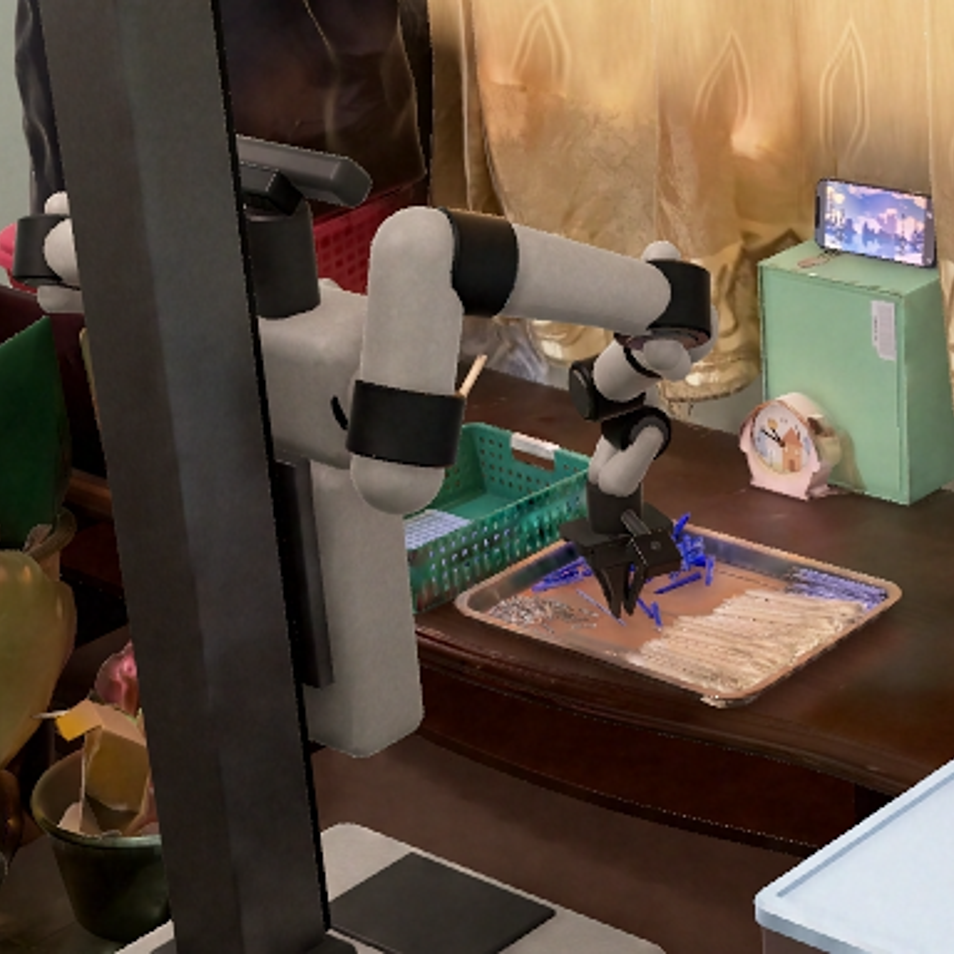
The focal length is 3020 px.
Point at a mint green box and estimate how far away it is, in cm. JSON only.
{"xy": [910, 436], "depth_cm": 327.4}
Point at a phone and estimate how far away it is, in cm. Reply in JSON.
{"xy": [853, 222], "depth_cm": 331.9}
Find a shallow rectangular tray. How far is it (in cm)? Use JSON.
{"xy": [517, 580], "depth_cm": 316.7}
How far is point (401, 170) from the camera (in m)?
3.674
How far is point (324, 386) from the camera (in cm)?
257.8
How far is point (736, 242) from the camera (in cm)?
336.0
